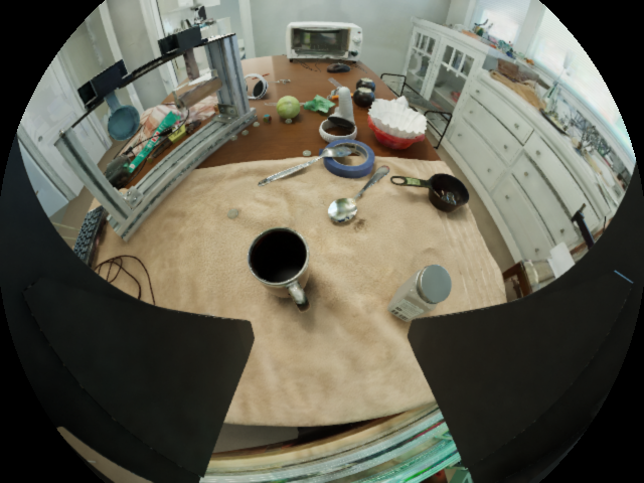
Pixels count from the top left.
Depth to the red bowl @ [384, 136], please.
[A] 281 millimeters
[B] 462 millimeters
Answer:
B
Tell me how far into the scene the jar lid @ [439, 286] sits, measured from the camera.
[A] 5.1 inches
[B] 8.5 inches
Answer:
B
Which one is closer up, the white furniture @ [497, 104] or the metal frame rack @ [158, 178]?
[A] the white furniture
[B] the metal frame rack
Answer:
B
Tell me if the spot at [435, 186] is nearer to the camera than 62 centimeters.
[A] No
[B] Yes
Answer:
B
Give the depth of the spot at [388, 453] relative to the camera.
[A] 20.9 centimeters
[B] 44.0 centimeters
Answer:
A
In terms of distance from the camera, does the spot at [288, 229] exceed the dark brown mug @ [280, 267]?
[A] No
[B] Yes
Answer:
A
